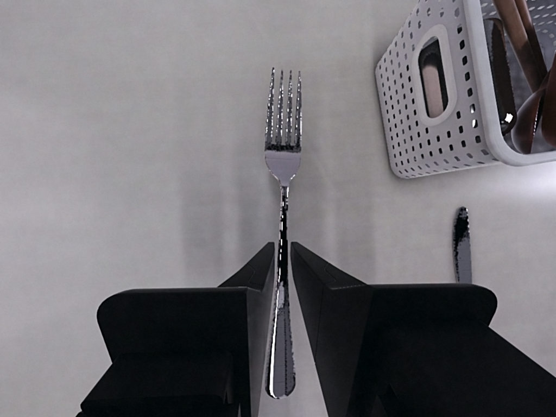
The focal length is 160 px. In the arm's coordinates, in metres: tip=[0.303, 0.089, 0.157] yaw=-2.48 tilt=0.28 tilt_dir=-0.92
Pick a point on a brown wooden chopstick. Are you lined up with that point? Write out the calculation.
Brown wooden chopstick: at (513, 36)
Where the gripper would land: (276, 233)
Error right in the picture ≈ 0.171 m
Error up in the picture ≈ 0.153 m
Picture right, in the arm's axes = (cos(yaw), sin(yaw)) = (cos(-2.48), sin(-2.48)) = (-0.789, -0.614)
Picture up, in the arm's axes = (-sin(yaw), cos(yaw)) = (0.614, -0.789)
Move = error right * picture right + error up * picture up = 0.171 * (-0.789, -0.614) + 0.153 * (0.614, -0.789) = (-0.041, -0.226) m
New position = tip + move = (0.303, 0.089) + (-0.041, -0.226) = (0.262, -0.137) m
Distance to move = sqrt((-0.041)^2 + (-0.226)^2) = 0.230 m
Lined up (within 0.02 m)? 0.230 >= 0.02, so no
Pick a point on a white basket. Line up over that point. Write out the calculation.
White basket: at (472, 157)
Where the gripper would land: (276, 233)
Error right in the picture ≈ 0.217 m
Error up in the picture ≈ 0.085 m
Picture right, in the arm's axes = (cos(yaw), sin(yaw)) = (cos(-2.48), sin(-2.48)) = (-0.789, -0.614)
Picture up, in the arm's axes = (-sin(yaw), cos(yaw)) = (0.614, -0.789)
Move = error right * picture right + error up * picture up = 0.217 * (-0.789, -0.614) + 0.085 * (0.614, -0.789) = (-0.119, -0.200) m
New position = tip + move = (0.303, 0.089) + (-0.119, -0.200) = (0.184, -0.111) m
Distance to move = sqrt((-0.119)^2 + (-0.200)^2) = 0.233 m
Lined up before moving (within 0.02 m)? 0.233 >= 0.02, so no
